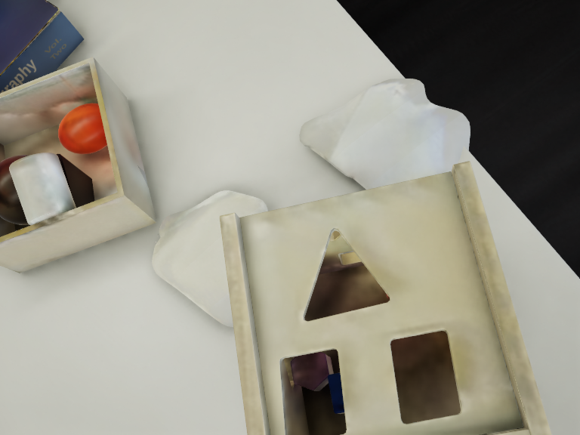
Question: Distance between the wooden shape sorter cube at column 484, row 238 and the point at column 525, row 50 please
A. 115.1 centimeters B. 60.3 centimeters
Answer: A

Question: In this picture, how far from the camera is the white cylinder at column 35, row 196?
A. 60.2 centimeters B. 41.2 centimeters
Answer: B

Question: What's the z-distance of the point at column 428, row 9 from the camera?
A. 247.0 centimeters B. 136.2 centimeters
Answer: B

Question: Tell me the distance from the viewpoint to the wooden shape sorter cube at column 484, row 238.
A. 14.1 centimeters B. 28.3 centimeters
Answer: B

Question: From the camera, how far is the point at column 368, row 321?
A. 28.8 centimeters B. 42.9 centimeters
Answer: A

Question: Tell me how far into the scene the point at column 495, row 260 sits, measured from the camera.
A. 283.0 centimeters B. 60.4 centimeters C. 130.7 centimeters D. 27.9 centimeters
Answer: D

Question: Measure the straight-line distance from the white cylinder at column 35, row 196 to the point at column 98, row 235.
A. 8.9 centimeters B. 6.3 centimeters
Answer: B

